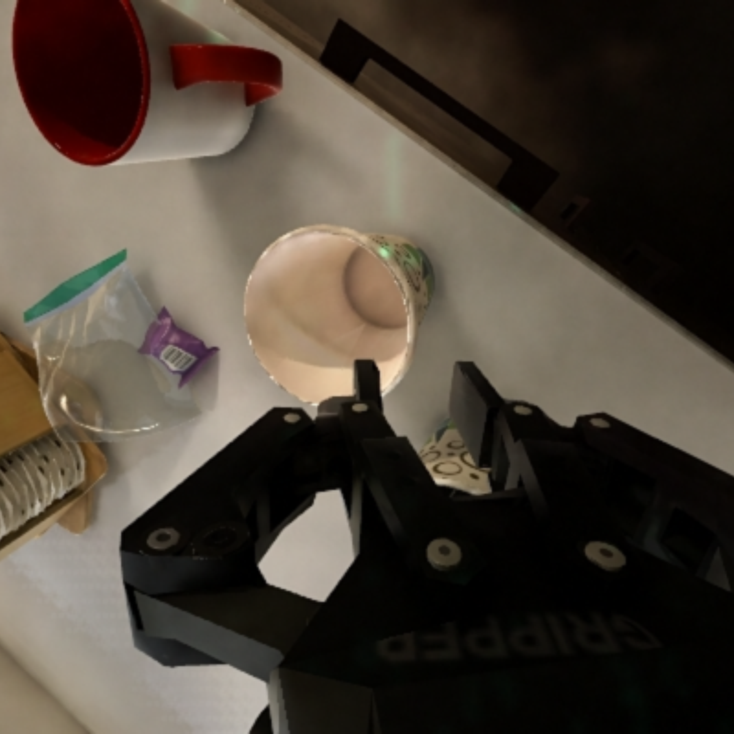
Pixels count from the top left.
My fingers reach point [202, 57] once I move 90 millimetres left, 124 millimetres up and 105 millimetres forward.
To line the gripper up with the cup at [333, 274], it needs to move 27 millimetres left.
The horizontal and vertical correction to target the white red mug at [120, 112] is 162 millimetres left and 109 millimetres up.
The left-right offset of the purple wrapper with respect to the end effector is 149 millimetres left.
In the gripper's forward direction, the gap from the tips to the cup at [333, 274] measures 144 millimetres.
Pointing the fingers straight at point [147, 11] calls for a shift of 114 millimetres left and 143 millimetres up.
Along where the gripper points, the separation between its tips and the clear plastic bag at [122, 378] is 222 millimetres.
